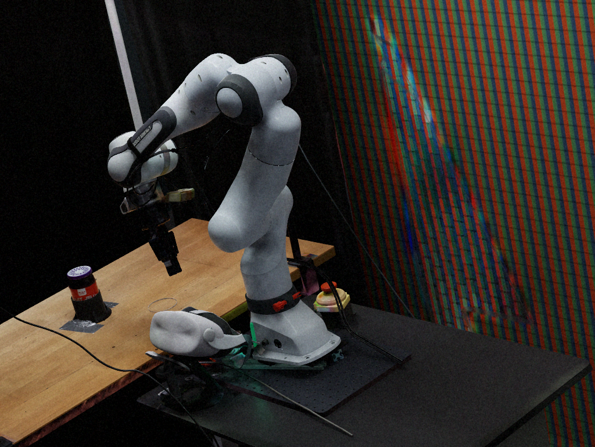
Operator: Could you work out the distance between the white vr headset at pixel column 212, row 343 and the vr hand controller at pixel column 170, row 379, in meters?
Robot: 0.16 meters
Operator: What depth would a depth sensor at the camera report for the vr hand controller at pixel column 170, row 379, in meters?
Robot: 3.66 meters
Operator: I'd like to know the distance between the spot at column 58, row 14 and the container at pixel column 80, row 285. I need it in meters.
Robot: 0.91 meters
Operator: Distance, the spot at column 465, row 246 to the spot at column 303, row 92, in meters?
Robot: 0.61 meters
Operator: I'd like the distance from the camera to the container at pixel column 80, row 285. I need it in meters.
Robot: 4.16 meters
